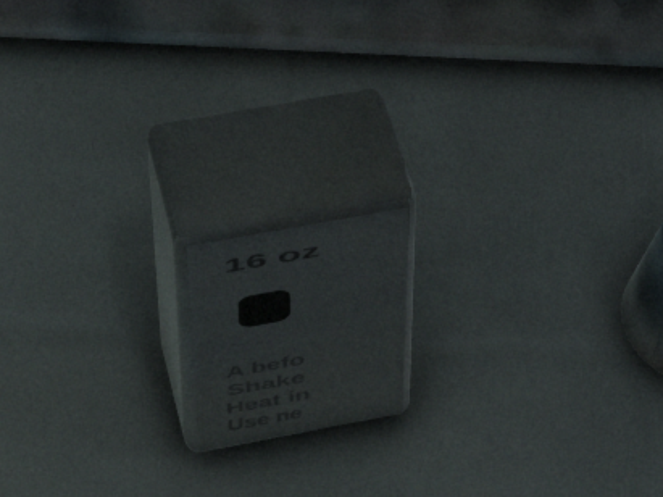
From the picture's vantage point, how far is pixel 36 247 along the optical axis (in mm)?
853

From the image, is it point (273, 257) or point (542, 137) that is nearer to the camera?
point (273, 257)

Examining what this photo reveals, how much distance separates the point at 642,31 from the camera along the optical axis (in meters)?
0.898

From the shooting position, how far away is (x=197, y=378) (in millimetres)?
778

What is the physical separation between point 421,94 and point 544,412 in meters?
0.121

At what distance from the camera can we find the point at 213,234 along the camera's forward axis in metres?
0.736

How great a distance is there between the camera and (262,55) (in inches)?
35.49

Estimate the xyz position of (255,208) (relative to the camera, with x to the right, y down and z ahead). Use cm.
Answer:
(-1.9, -1.0, 73.9)

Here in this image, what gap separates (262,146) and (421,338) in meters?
0.106

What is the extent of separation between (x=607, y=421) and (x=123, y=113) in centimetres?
17.7

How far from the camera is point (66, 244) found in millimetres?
854

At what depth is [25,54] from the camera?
2.951 feet

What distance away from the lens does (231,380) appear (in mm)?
783

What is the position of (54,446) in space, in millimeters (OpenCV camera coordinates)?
(-75, 54, 810)

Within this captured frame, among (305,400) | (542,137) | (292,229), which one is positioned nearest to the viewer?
(292,229)

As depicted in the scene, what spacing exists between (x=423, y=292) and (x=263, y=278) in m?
0.103

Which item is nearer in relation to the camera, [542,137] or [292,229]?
[292,229]
